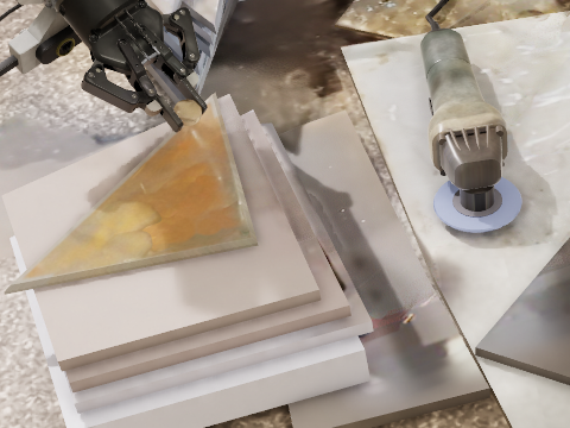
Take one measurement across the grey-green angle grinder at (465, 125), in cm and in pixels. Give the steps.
Actual size ≈ 8.5 cm
Endpoints: (427, 129), (505, 122)
Apparent size = √((505 − 427)² + (129 − 122)²) = 78 px
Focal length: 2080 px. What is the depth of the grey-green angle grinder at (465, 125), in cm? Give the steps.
Depth = focal length × actual size ÷ apparent size = 2080 × 8.5 ÷ 78 = 226.7 cm
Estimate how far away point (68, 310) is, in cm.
210.0
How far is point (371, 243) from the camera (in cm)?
223.8
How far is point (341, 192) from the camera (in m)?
2.29
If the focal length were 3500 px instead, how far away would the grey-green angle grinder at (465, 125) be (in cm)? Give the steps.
Depth = focal length × actual size ÷ apparent size = 3500 × 8.5 ÷ 78 = 381.4 cm
